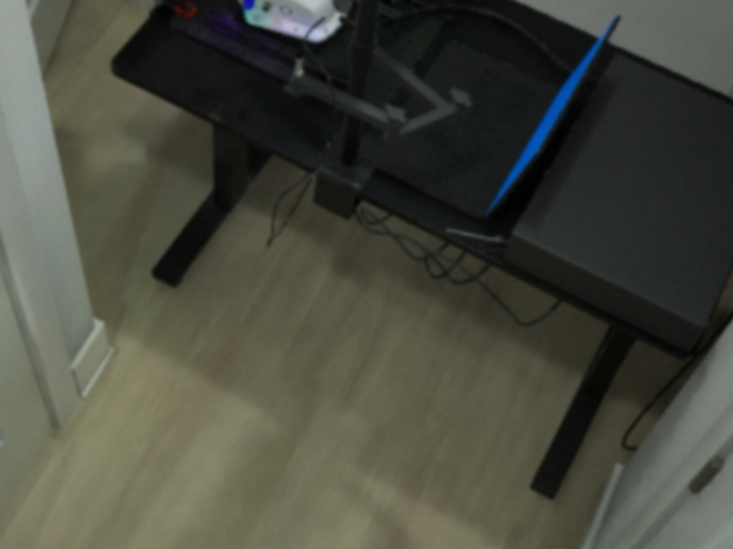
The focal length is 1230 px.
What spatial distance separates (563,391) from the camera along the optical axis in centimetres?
297.9

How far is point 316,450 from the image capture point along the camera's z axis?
9.329 ft

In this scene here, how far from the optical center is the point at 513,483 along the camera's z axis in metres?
2.849

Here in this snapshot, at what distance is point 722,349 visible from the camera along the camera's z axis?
2079 millimetres

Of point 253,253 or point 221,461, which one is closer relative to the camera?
point 221,461

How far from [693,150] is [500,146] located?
0.345 meters

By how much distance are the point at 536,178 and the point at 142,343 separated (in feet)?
3.697

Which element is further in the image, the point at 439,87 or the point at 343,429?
the point at 343,429

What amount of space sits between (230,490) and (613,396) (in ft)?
3.095

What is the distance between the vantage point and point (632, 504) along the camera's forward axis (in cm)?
230.1

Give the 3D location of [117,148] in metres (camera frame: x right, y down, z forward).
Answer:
(-0.655, -0.333, 3.217)

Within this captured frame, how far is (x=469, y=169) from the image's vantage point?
7.413 feet

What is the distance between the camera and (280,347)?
2968 millimetres

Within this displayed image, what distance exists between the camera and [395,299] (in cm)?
306.4

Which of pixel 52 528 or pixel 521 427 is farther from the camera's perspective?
pixel 521 427

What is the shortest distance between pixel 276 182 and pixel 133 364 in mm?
630

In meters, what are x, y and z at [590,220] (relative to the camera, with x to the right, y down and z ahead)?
(0.386, -0.093, 2.139)
